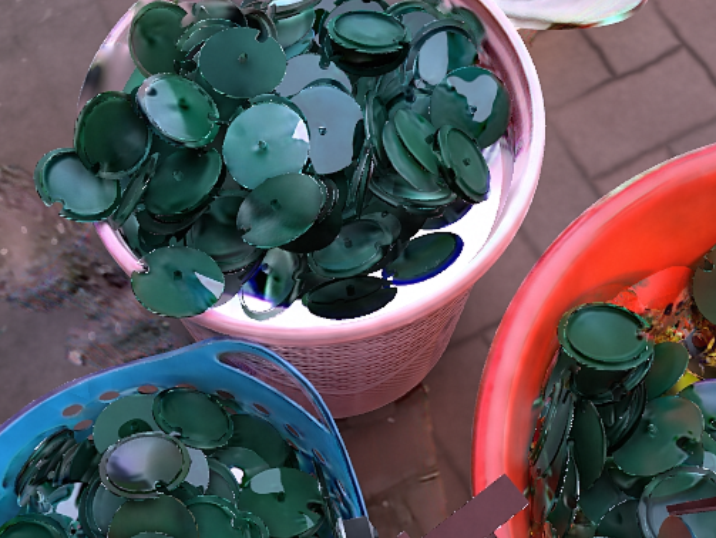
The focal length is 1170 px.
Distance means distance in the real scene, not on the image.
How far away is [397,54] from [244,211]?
21.8 cm

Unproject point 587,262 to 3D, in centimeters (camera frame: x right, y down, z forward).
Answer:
(18.7, -0.5, 96.1)

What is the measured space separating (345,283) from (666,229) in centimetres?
27.8

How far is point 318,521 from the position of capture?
39.72 inches

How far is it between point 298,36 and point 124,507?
1.497 feet

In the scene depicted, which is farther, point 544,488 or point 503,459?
point 544,488

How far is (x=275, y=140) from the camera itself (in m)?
1.001

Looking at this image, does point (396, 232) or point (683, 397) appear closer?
point (683, 397)

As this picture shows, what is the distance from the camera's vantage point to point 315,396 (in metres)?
0.962

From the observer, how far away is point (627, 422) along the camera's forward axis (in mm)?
930

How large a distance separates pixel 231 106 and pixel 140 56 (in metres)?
0.119

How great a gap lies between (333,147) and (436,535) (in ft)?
1.476

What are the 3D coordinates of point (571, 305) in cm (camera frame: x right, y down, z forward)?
(17.7, 3.0, 97.8)

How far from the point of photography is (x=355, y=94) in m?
1.069

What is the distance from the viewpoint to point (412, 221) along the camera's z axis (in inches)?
41.38

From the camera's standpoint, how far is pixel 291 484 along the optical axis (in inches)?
40.83

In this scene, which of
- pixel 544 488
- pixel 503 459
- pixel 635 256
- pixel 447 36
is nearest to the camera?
pixel 503 459

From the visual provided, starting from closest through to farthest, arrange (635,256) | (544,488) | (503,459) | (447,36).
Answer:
(503,459), (544,488), (635,256), (447,36)

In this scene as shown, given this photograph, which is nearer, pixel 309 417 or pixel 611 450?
pixel 611 450

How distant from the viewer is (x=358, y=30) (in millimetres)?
1068

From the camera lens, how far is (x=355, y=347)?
3.490 ft

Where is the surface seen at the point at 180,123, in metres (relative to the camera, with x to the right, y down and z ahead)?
(-0.154, -0.126, 1.017)

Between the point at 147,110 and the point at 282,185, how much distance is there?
134mm
